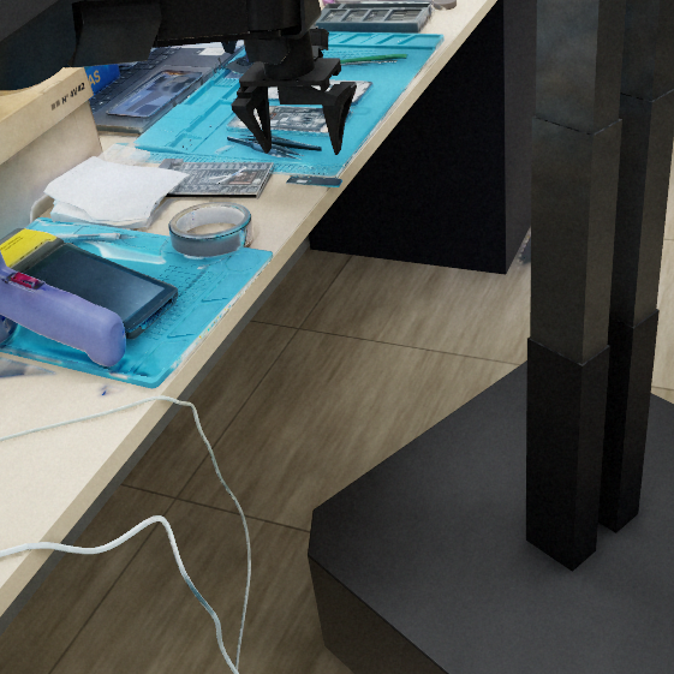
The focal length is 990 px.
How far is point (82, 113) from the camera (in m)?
1.258
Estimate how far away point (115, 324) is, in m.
0.922
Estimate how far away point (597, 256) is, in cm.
105.0
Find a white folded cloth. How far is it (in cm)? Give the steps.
Location: (117, 198)
Edge pixels: (47, 186), (162, 198)
Apparent size = sqrt((162 - 47)^2 + (198 - 186)^2) = 116 px
True size: about 14.6 cm
Distance from the camera = focal length * true size / apparent size = 990 * 14.6 / 116 = 124.6 cm
